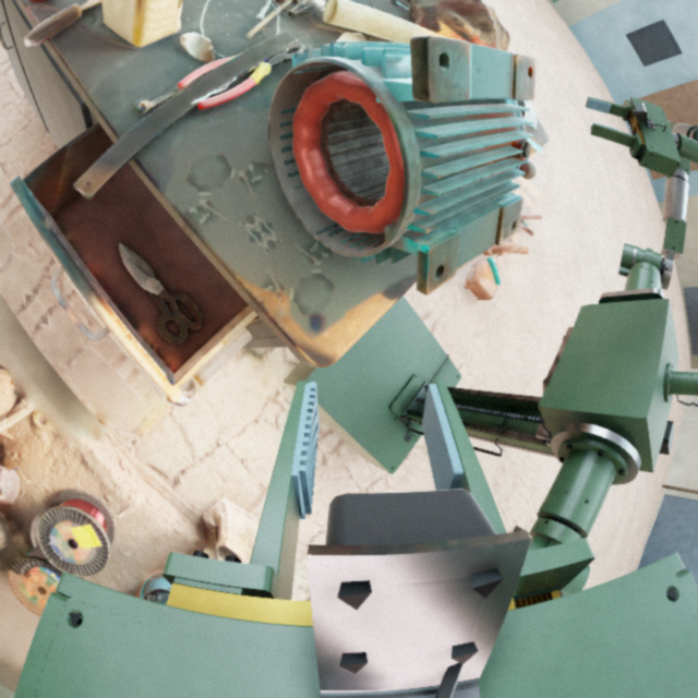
What's the distance to the spot at pixel (x=509, y=81) from the camera position?
Around 216 millimetres.
The flat metal bar at (x=91, y=187) or the scissors at (x=145, y=279), which one's closer?
The flat metal bar.
Taking the spot at pixel (x=501, y=598) as the reference, how far behind it is the spot at pixel (x=387, y=454) in depth?
Around 1237 millimetres.
